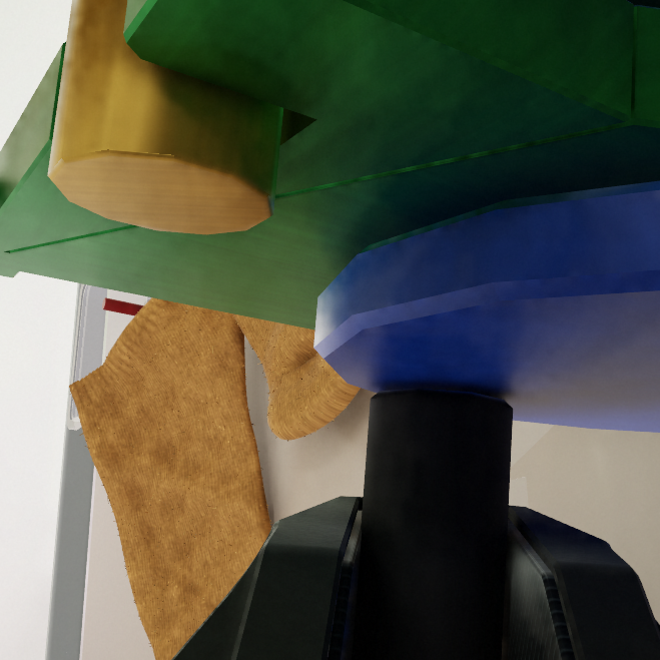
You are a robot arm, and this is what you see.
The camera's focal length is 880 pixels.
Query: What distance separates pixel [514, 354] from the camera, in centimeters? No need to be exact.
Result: 7cm
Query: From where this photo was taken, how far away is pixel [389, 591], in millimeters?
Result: 90mm
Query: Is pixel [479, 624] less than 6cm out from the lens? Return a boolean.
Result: false
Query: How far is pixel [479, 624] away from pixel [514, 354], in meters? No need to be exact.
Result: 0.03m
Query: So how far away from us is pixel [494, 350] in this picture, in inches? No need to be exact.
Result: 3in
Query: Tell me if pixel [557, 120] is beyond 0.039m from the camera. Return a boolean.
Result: true
